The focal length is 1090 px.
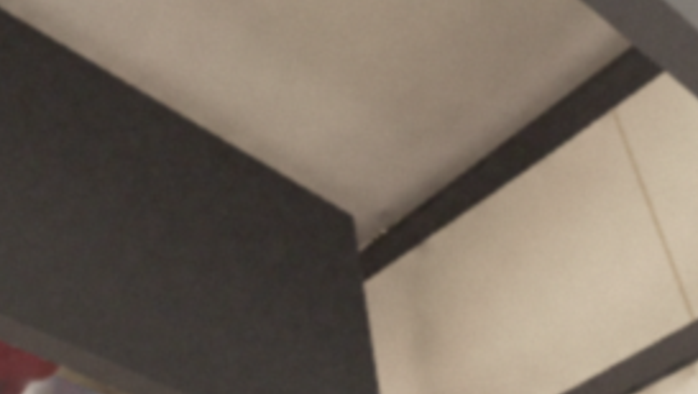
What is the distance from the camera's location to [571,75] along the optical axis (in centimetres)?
104.5

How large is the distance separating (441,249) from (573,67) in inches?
8.26

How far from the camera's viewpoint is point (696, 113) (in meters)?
0.952

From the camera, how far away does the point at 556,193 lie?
3.356ft

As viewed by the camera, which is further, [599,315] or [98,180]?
[599,315]

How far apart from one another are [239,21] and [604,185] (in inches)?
13.63

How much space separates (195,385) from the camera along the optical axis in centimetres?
78.0

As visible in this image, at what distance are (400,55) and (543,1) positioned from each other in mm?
128

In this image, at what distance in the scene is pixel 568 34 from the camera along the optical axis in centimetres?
100.9

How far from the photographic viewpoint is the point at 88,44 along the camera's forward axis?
947 millimetres

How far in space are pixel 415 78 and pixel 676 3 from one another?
0.462 meters

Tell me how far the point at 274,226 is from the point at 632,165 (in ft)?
1.013

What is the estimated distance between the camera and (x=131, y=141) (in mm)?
890

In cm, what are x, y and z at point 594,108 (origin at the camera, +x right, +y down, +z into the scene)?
(21.3, -7.6, 101.1)

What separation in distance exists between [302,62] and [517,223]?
0.248 metres

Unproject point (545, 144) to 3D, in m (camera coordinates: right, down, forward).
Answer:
(0.177, -0.046, 1.037)

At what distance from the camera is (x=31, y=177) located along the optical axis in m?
0.778

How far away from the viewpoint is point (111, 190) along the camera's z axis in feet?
2.740

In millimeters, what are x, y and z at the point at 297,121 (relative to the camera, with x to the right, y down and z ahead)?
(-49, -71, 1045)
